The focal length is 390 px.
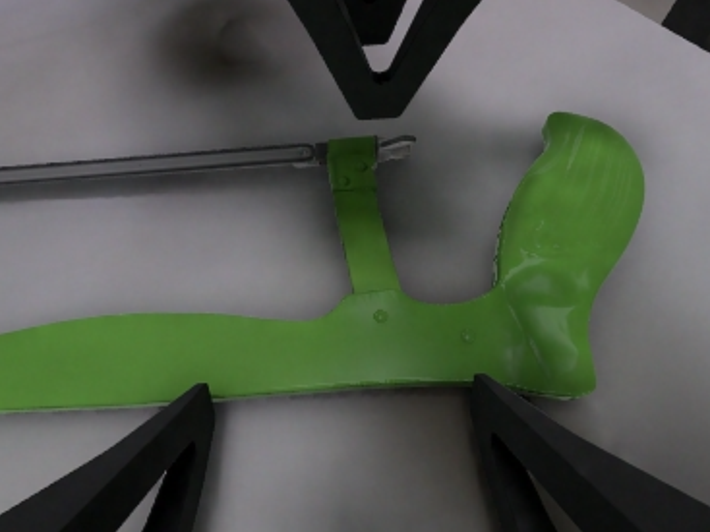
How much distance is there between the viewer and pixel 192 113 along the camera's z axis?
195mm

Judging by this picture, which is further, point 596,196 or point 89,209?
point 89,209

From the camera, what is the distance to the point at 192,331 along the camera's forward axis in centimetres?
12.2

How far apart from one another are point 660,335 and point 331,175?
0.408 feet

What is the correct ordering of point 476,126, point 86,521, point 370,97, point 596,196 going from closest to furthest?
point 86,521 < point 370,97 < point 596,196 < point 476,126

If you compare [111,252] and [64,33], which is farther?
[64,33]

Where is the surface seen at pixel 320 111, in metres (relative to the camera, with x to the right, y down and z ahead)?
(-0.019, -0.079, 0.193)

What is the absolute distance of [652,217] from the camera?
6.16 inches

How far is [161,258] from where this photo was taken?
5.88 inches

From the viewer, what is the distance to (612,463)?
6.6cm

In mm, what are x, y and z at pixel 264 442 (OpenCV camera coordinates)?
(-28, 53, 115)

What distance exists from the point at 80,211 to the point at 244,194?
73mm

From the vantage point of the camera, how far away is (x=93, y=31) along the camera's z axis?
0.786 feet

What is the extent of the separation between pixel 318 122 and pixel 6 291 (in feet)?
0.492

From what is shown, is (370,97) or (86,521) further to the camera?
(370,97)

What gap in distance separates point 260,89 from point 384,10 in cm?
9.3

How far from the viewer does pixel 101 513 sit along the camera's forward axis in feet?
0.197

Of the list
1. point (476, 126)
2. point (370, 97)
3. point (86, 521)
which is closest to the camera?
point (86, 521)

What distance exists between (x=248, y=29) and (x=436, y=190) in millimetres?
170

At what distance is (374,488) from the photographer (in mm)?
110

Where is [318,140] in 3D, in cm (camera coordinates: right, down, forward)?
(-1.9, -6.1, 18.2)

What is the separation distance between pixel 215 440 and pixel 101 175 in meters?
0.120

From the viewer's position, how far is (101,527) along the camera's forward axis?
0.197 ft
